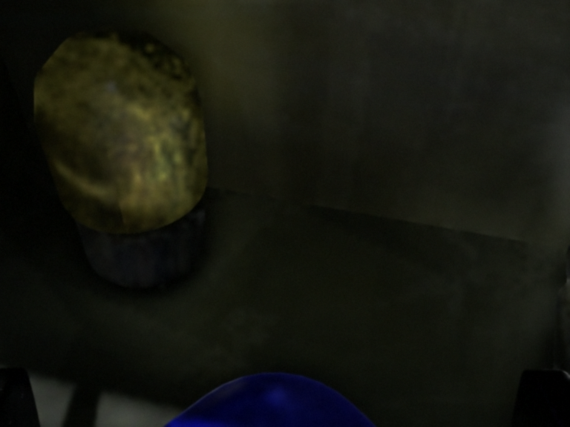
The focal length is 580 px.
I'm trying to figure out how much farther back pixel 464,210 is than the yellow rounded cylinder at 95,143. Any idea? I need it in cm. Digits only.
5.6
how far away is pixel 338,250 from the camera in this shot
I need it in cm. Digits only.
18.6
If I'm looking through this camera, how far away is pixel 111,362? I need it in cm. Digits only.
15.5
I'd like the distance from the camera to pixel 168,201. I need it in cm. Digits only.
14.9
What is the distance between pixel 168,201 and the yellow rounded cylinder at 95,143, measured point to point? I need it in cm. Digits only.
2.5
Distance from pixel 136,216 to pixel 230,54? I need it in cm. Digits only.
5.6
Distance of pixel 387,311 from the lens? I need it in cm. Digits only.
16.8
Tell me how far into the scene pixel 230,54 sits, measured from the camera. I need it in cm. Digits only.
16.9
